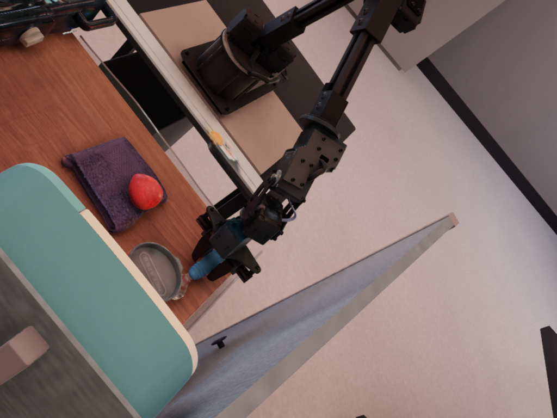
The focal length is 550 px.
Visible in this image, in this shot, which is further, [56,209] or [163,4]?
[163,4]

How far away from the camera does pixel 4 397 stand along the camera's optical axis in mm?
410

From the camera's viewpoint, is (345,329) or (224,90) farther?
(345,329)

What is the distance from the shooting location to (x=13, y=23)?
639mm

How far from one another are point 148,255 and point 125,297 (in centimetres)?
13.8

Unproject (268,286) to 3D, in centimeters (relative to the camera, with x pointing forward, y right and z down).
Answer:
(190.6, -3.3, 26.7)

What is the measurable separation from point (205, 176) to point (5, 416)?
1.541 meters

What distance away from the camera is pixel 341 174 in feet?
8.639

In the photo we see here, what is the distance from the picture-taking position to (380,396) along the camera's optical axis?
2062 millimetres

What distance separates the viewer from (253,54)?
850 millimetres

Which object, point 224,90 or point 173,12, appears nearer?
point 224,90

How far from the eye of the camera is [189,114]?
87.0 centimetres

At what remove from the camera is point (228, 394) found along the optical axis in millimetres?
454

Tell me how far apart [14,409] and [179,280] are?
0.689ft

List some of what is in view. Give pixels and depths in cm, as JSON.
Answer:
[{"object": "red rounded toy", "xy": [146, 185], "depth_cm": 65.3}]

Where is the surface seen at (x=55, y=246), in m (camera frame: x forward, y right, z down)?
(0.419, -0.169, 0.029)

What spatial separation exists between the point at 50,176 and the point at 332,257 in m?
1.870

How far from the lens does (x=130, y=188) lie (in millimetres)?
659
